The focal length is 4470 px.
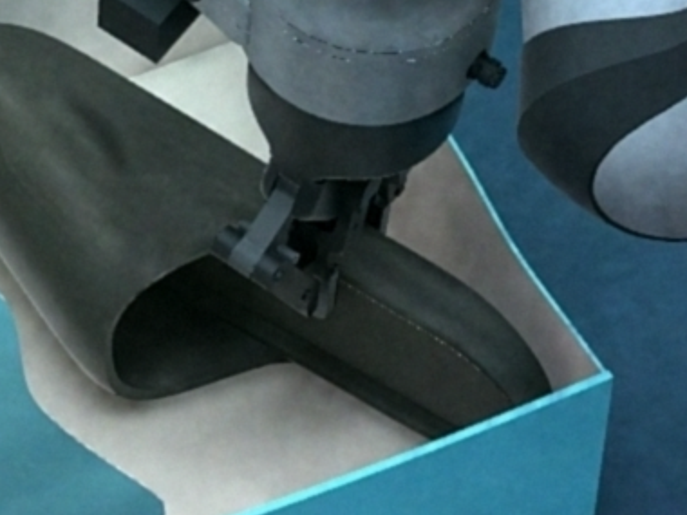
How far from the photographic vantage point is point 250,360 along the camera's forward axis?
5.574ft

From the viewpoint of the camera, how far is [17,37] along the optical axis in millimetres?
1670

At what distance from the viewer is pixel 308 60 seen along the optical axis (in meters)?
1.45

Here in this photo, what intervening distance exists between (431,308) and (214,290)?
127 millimetres

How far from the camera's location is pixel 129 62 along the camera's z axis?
5.893 ft

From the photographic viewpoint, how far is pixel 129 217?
5.339ft

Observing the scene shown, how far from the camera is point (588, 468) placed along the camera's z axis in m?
1.63

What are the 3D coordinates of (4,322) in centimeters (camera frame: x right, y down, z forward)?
(-10.5, 2.0, 138.0)

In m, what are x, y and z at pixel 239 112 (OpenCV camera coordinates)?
(-0.042, -0.058, 1.795)

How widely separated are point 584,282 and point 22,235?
23.3 cm

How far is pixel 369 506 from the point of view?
1.57 m

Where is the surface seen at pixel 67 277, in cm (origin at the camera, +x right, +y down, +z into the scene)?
(-10.1, 0.7, 163.6)

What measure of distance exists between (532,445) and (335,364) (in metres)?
0.12

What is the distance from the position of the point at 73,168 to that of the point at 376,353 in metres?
0.13

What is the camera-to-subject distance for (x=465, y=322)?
5.280 feet

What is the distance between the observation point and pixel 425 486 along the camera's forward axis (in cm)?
158.2
